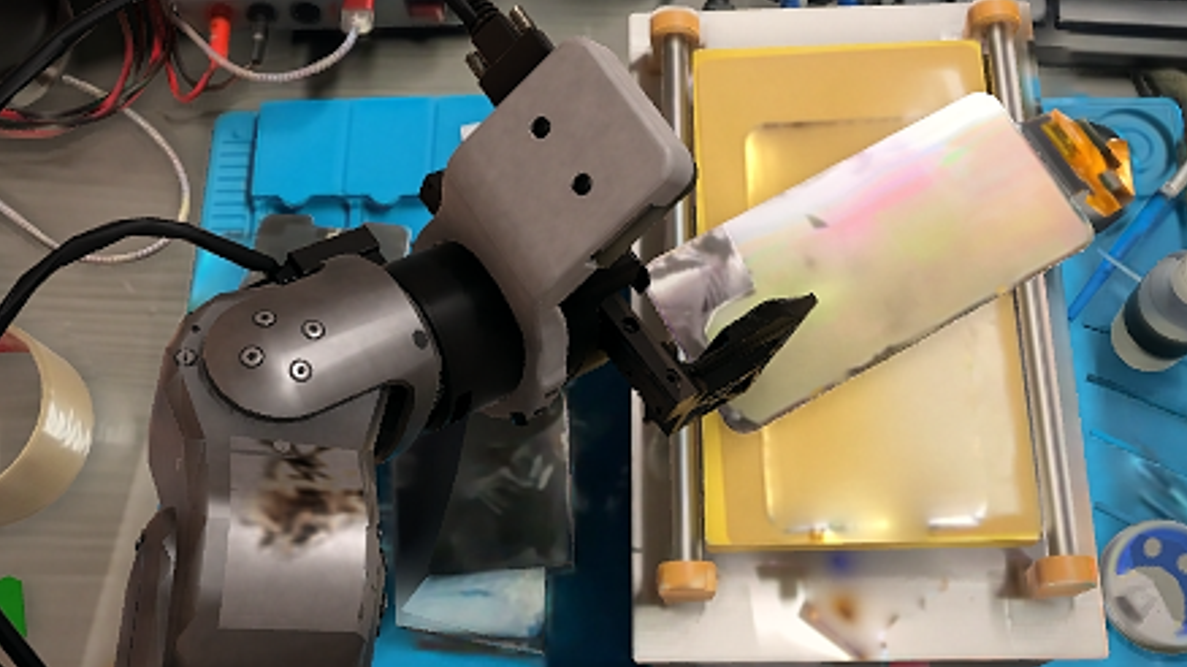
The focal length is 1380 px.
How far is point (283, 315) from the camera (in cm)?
34.3
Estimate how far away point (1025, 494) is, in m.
0.469
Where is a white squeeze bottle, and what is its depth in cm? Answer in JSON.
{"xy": [1144, 345], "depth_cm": 57.6}
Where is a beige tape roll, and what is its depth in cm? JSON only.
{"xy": [12, 492], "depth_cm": 57.5}
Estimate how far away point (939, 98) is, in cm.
52.5
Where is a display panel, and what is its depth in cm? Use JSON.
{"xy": [865, 264], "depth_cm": 49.9}
